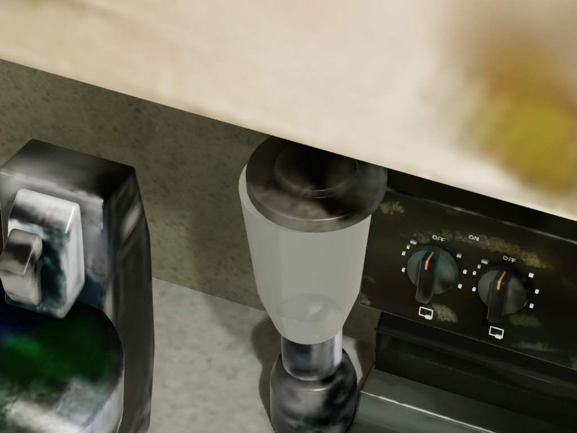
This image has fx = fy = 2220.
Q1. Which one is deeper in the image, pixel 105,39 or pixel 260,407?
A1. pixel 260,407

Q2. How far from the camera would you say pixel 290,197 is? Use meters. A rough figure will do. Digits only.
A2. 2.1

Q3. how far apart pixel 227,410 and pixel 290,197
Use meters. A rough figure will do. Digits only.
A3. 0.4

